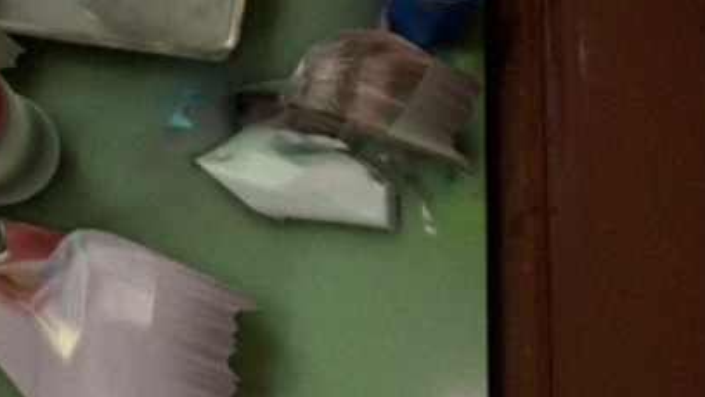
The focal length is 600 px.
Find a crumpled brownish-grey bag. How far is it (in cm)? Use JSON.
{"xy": [404, 80], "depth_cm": 44.3}
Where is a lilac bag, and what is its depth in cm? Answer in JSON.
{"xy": [163, 333], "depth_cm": 40.3}
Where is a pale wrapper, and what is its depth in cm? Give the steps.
Position in the image: (298, 174)
Endpoints: (195, 159), (396, 194)
Size in the image = √((396 − 195)² + (194 − 159)²) = 204 px
Physical size ≈ 16.5 cm
Depth = focal length × physical size ÷ size in the image = 600 × 16.5 ÷ 204 = 48.5 cm
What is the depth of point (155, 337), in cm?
39.9
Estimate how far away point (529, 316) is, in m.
0.415
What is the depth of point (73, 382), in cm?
39.6
